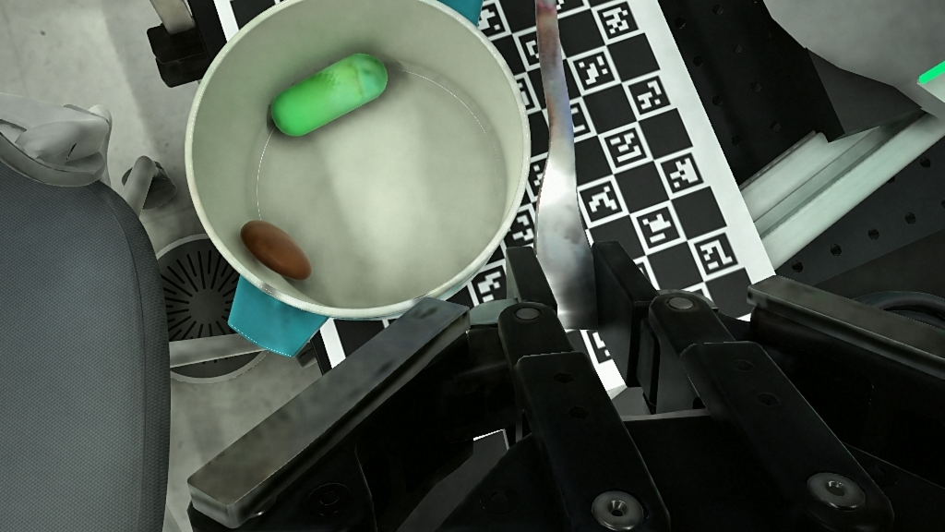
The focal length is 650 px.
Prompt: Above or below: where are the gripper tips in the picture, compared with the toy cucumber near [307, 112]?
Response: Below

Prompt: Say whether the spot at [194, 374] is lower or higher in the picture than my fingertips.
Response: Lower

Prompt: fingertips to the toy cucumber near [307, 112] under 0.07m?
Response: No

